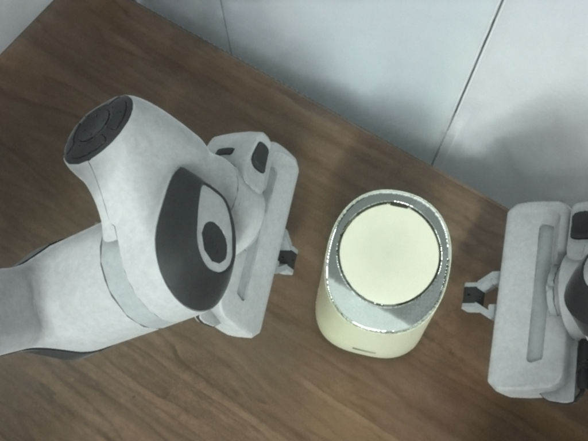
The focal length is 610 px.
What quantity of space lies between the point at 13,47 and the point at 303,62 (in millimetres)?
429

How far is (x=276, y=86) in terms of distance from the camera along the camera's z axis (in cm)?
86.3

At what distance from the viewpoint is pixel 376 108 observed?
96.1cm

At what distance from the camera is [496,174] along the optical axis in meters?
0.919

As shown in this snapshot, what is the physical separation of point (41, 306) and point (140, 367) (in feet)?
0.949

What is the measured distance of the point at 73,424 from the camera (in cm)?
70.6

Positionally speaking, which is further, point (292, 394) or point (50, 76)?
point (50, 76)

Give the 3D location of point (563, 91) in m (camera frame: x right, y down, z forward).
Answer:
(0.307, -0.147, 0.699)

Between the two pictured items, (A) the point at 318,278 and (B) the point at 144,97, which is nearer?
(A) the point at 318,278

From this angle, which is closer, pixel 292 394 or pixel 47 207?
pixel 292 394

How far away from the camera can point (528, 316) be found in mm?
600

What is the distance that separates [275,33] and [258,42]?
58 mm

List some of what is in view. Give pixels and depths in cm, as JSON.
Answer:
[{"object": "cream colored bin", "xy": [374, 251], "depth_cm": 62.8}]

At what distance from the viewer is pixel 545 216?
63.0 cm

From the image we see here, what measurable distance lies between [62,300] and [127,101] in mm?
157

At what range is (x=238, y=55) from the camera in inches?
41.79

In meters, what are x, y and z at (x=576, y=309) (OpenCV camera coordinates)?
(0.200, 0.063, 0.434)

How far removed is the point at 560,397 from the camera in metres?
0.561
